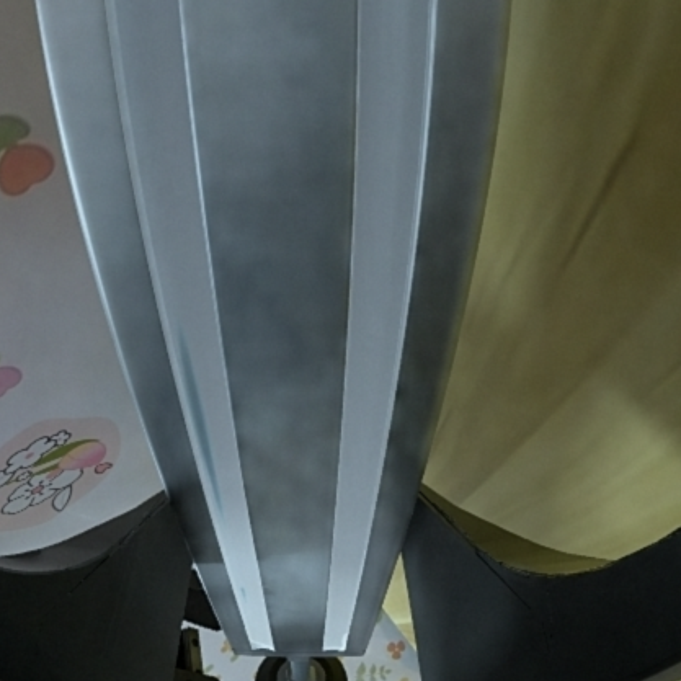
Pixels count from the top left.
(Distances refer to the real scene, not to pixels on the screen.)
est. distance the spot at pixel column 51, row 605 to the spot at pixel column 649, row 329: 16.3 cm
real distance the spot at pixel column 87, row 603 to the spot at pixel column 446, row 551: 6.9 cm
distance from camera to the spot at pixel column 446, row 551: 9.4 cm
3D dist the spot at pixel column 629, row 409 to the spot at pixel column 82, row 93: 17.6 cm
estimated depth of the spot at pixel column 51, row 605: 5.3 cm
